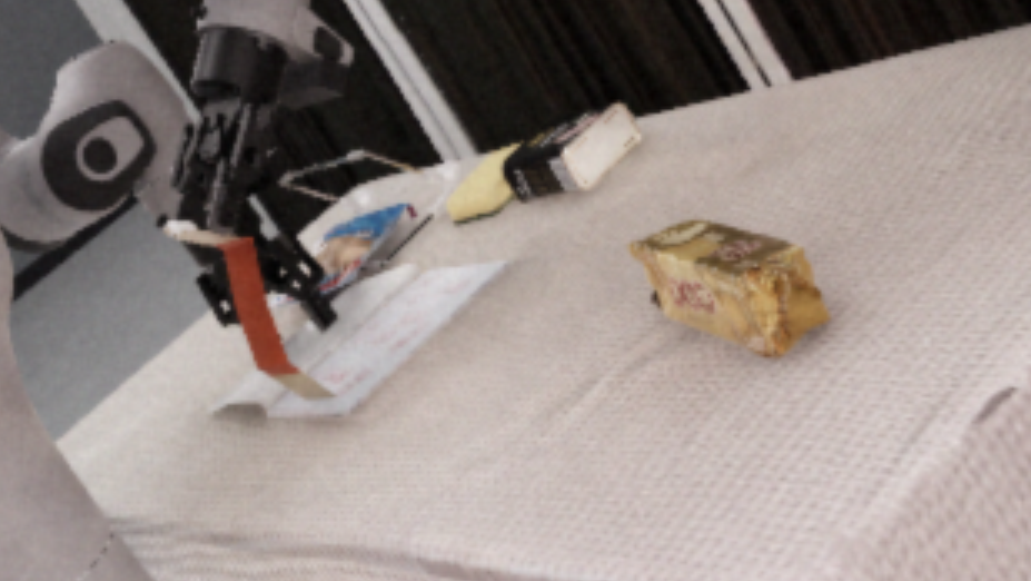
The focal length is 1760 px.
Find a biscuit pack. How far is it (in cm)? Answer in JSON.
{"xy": [732, 292], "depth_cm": 107.3}
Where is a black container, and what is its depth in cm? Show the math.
Position in the image: (585, 141)
Endpoints: (516, 196), (627, 107)
Apparent size = √((627 − 516)² + (196 − 107)²) = 142 px
Physical size ≈ 12.7 cm
Depth = focal length × physical size / apparent size = 1760 × 12.7 / 142 = 157.4 cm
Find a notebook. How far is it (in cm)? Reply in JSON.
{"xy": [402, 325], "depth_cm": 152.2}
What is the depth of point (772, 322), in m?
1.048
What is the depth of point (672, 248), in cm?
115.0
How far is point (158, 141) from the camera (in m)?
1.592
